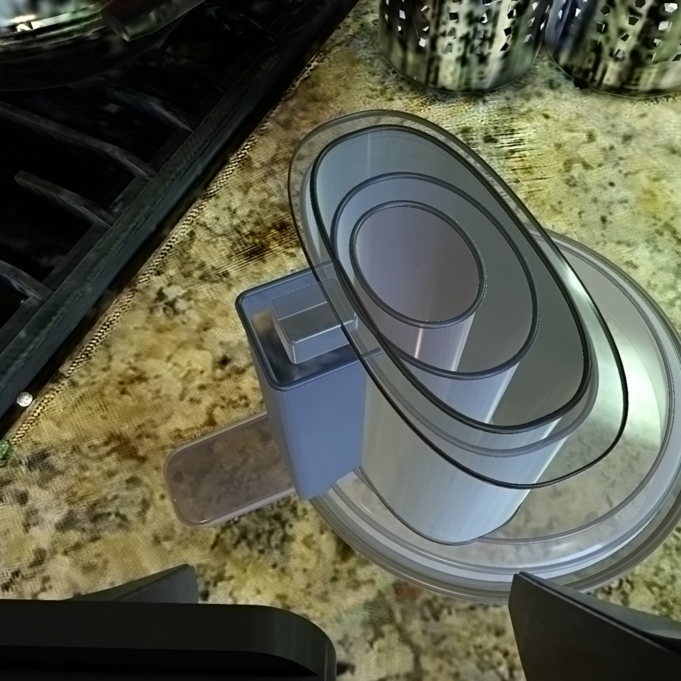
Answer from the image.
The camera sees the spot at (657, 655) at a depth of 9 cm.
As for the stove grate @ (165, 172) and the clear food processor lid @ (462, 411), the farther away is the stove grate.
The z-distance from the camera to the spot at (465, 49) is 43 cm.
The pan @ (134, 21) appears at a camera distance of 31 cm.
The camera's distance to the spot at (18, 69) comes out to 37 cm.
